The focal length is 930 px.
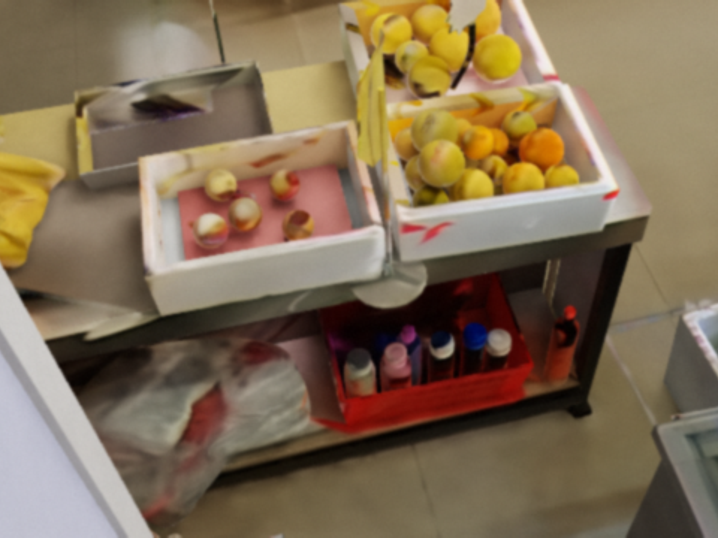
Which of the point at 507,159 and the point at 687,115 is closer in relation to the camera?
the point at 507,159

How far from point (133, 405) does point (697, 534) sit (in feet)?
4.232

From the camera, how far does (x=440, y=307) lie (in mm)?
2393

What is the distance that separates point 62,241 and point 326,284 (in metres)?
0.521

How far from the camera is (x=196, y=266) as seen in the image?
5.172ft

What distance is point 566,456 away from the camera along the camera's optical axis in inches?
91.73

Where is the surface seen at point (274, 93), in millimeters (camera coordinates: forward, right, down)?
(2027, -182, -380)

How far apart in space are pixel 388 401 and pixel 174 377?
1.646ft

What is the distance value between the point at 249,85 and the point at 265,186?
338 millimetres

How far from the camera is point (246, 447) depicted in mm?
2202

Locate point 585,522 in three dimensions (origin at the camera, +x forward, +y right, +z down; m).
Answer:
(2.222, 0.543, 0.608)

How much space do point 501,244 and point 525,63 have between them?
44.3cm

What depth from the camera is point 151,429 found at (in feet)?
7.014

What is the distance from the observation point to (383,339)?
2.379 metres

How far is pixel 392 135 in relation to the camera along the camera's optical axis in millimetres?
1810

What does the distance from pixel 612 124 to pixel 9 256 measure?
2025mm

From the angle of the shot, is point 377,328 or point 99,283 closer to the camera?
point 99,283

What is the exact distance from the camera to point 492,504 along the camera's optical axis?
7.421ft

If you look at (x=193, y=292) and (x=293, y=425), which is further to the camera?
(x=293, y=425)

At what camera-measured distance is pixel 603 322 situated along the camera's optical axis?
209.1cm

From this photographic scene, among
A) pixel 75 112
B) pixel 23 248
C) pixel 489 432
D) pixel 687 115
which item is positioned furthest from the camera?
pixel 687 115

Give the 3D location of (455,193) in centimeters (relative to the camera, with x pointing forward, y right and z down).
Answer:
(167.2, 17.3, -13.6)

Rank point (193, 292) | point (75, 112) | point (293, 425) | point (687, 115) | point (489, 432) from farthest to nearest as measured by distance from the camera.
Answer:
point (687, 115)
point (489, 432)
point (293, 425)
point (75, 112)
point (193, 292)
